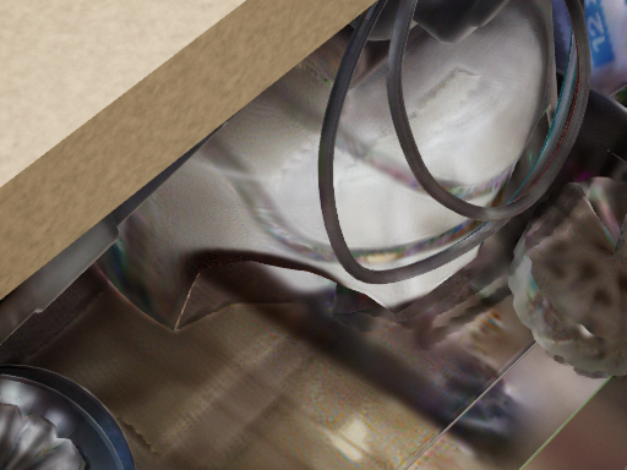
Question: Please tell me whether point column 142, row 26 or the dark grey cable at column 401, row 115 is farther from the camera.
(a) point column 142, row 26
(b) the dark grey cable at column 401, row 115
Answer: (b)

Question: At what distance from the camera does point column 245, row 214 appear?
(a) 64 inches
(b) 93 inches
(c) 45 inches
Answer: (c)

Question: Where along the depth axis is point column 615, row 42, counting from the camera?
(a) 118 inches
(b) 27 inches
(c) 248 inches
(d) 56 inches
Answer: (d)

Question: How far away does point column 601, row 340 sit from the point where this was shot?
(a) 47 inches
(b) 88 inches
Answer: (a)

